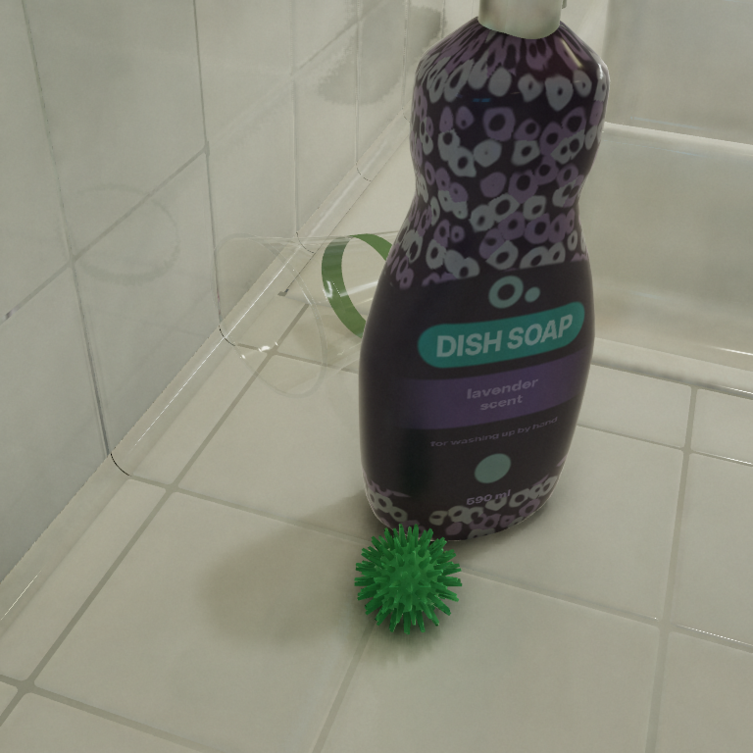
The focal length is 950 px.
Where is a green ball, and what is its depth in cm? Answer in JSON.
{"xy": [398, 573], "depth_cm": 36.1}
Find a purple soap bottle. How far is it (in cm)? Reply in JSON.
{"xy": [514, 352], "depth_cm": 35.7}
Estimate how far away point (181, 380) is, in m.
0.488
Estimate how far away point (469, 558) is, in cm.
40.8
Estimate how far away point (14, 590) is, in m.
0.381
